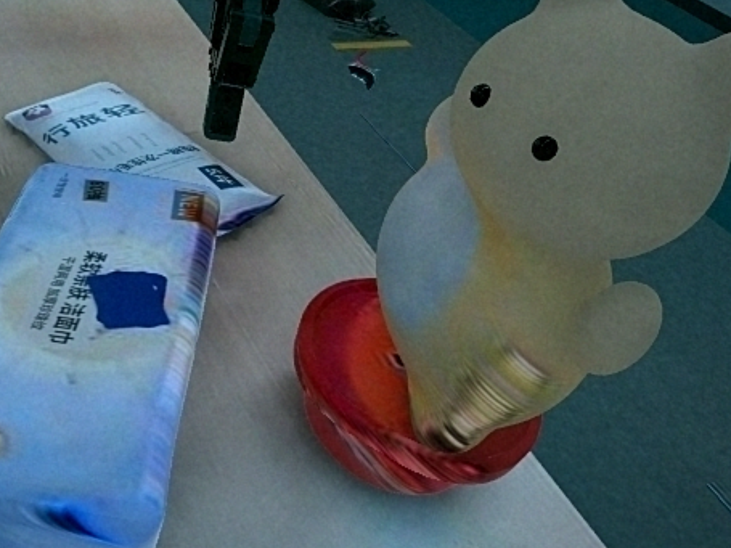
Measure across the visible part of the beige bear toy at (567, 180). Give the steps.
Actual size ≈ 18.3 cm
Endpoints: (425, 446), (653, 20)
Size in pixels = √((653 - 425)² + (446 - 20)²) = 483 px
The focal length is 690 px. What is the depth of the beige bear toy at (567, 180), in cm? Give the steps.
Distance = focal length · actual size / size in pixels = 690 · 18.3 / 483 = 26.1 cm
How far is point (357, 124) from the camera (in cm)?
213.0
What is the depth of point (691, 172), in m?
0.206
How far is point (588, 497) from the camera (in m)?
1.289
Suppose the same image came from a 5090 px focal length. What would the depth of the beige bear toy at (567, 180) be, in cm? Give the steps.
Distance = focal length · actual size / size in pixels = 5090 · 18.3 / 483 = 192.9 cm
